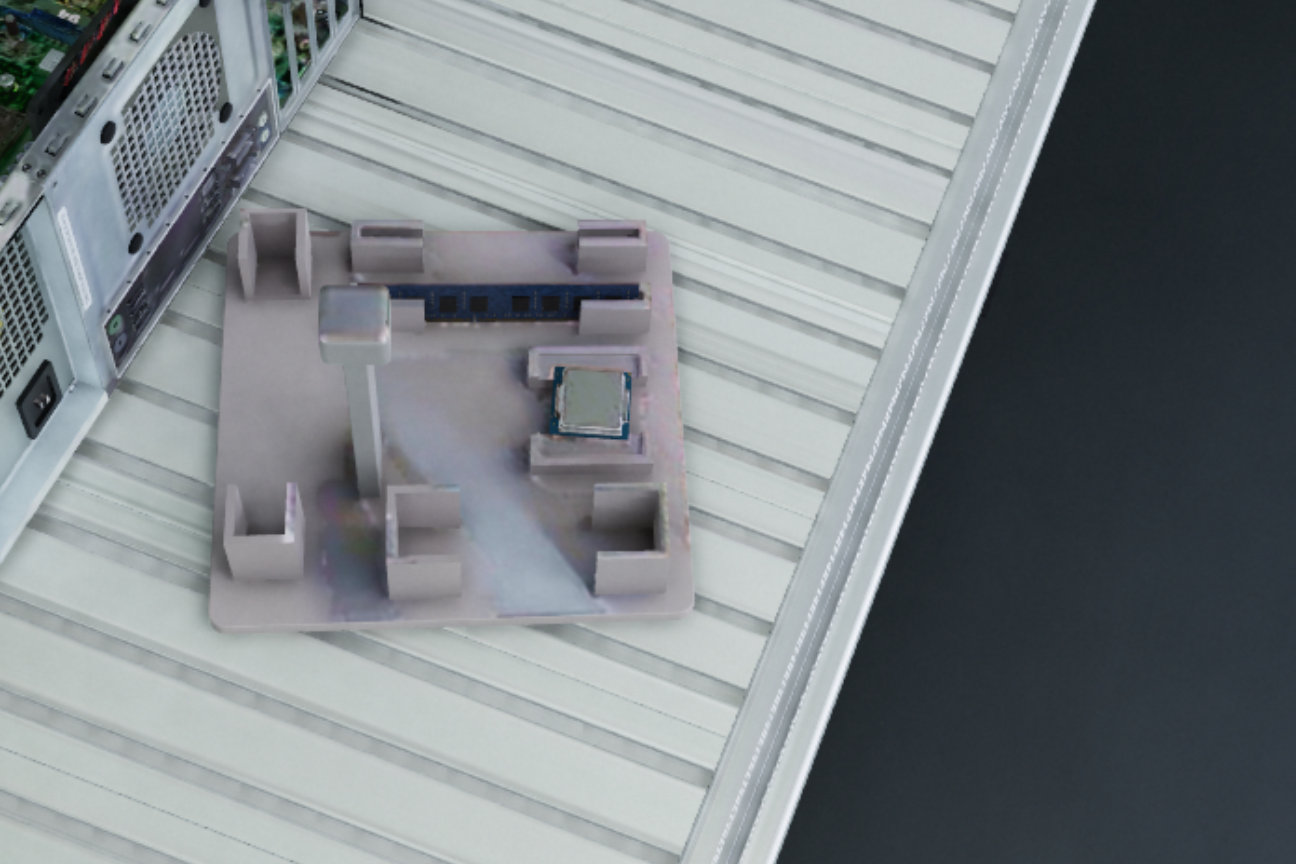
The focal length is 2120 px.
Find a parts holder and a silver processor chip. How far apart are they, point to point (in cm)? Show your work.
Parts holder: at (488, 518), depth ≈ 98.4 cm
Silver processor chip: at (589, 401), depth ≈ 100.6 cm
Difference in the image plane ≈ 7.0 cm
Depth difference = 100.6 − 98.4 = 2.2 cm
Straight-line distance = √(difference in the image plane² + depth difference²) = √(7.0² + 2.2²) = 7.3 cm
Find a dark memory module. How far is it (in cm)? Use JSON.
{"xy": [535, 295], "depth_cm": 102.2}
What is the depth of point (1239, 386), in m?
2.053
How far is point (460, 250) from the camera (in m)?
1.055
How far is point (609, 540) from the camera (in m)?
0.987
